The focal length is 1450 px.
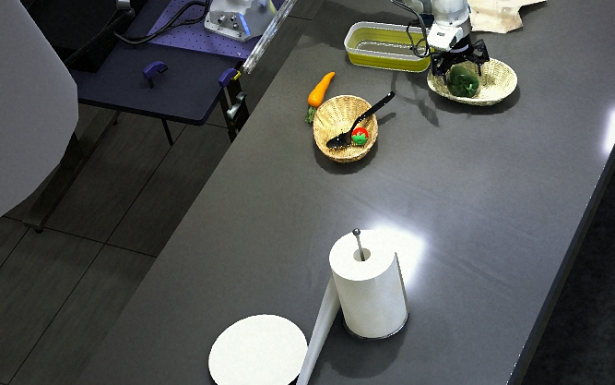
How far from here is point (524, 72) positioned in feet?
12.456

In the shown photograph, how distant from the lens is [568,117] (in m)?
3.657

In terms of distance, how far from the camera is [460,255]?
11.215 ft

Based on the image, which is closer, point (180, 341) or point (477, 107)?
point (180, 341)

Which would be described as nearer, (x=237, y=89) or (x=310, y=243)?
(x=310, y=243)

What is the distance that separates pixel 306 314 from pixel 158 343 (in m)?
0.356

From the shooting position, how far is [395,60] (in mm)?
3853

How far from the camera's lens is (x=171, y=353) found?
3378mm

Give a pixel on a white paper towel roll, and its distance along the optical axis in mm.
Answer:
(360, 270), 3156 mm

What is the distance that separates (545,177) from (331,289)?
0.653 m

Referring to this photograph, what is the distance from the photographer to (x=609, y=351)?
4.259 metres

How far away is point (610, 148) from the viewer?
3.561 m

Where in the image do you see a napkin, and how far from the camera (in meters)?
(501,21), 3.937 meters

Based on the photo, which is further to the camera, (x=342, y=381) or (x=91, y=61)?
(x=91, y=61)

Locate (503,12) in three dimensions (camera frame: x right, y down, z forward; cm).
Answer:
(53.4, -48.9, 394.2)

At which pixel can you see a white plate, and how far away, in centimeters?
[268, 366], 328.6 centimeters

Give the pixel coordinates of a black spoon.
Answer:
(339, 142)

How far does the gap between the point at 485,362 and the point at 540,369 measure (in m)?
1.109

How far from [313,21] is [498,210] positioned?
0.912 m

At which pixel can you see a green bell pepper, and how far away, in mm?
[459,87], 3731 mm

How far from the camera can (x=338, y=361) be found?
3.274 meters

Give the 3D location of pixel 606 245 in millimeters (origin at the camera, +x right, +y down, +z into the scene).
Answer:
(935, 164, 4529)

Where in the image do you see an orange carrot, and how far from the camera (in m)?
(313, 96), 3.824 m
